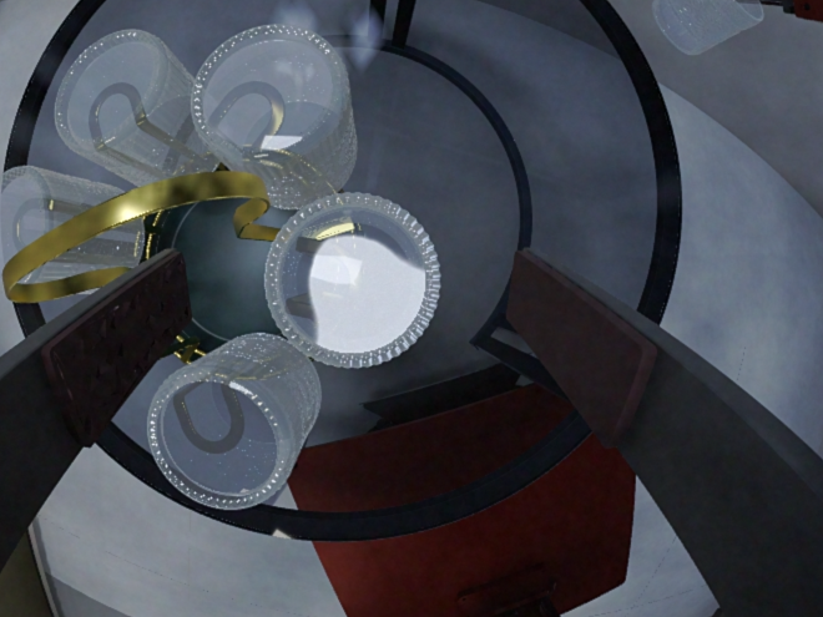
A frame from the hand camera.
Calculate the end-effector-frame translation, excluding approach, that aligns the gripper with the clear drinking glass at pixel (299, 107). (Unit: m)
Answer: Left: 0.021 meters / up: 0.052 meters.
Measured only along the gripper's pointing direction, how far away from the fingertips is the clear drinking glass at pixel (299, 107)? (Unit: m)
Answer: ~0.073 meters.
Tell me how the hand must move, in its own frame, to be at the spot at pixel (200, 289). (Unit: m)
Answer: Left: 0.130 meters / down: 0.075 meters / forward: 0.200 meters.
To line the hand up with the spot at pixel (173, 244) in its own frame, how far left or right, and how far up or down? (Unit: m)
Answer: Left: 0.155 meters / down: 0.038 meters.
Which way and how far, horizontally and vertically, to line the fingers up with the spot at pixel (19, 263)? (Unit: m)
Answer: Left: 0.119 meters / up: 0.007 meters.
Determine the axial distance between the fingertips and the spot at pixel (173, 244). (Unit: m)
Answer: ~0.212 meters.
